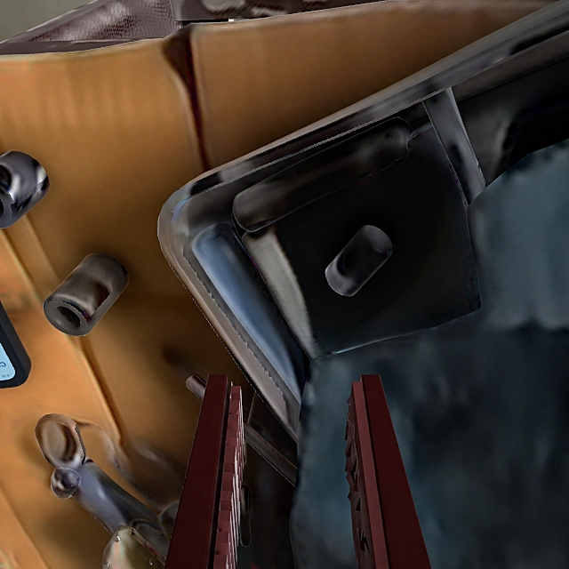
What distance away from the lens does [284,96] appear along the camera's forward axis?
0.206 meters

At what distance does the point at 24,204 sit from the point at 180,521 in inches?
7.04

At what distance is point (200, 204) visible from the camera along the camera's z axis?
0.742 ft

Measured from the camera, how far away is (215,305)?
0.767 ft

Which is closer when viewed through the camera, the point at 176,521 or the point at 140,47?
the point at 176,521

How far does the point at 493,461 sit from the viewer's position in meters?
0.224

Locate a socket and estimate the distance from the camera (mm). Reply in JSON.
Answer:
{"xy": [372, 257], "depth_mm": 190}

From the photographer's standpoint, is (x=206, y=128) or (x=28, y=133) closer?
(x=206, y=128)

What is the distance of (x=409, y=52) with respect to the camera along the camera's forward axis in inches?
7.41

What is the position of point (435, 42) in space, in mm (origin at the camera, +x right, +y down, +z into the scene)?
(44, -72, 185)

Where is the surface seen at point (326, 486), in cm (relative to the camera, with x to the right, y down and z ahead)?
(1.6, 7.6, 23.6)

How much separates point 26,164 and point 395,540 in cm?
21.1

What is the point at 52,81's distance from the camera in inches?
9.31

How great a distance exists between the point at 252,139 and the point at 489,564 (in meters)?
0.176

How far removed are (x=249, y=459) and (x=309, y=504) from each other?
8.7 centimetres

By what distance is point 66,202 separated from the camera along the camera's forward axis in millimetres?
263

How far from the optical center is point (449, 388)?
21.9 centimetres
